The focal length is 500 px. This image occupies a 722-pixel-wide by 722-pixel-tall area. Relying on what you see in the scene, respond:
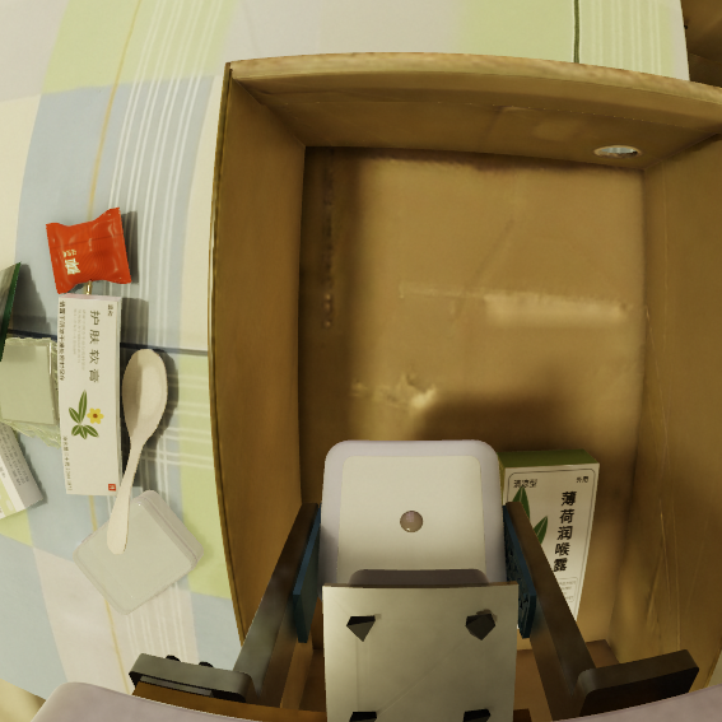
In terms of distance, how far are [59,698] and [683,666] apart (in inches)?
5.00

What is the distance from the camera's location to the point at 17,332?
0.31 metres

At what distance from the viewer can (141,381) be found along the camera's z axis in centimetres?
30.5

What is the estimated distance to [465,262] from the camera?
273 millimetres

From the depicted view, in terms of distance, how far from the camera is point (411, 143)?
10.03 inches

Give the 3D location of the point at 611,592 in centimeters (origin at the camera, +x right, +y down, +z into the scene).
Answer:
(16.8, 16.4, 29.3)

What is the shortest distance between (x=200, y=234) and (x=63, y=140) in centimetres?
13.5

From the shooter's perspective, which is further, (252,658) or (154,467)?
(154,467)

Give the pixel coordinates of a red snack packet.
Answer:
(103,254)

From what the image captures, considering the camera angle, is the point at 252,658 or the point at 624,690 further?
the point at 252,658

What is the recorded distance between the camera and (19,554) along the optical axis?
339 millimetres

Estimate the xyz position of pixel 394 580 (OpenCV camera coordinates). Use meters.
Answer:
(0.005, 0.035, 0.075)

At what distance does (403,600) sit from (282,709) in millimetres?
46

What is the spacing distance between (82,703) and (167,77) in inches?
12.93

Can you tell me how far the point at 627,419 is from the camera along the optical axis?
276mm

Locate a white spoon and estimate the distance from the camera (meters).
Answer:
[139, 396], 0.307 meters

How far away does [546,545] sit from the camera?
263 millimetres

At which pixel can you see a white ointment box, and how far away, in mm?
[88, 338], 270 mm

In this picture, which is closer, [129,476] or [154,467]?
[129,476]

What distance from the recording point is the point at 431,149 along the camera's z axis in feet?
0.87
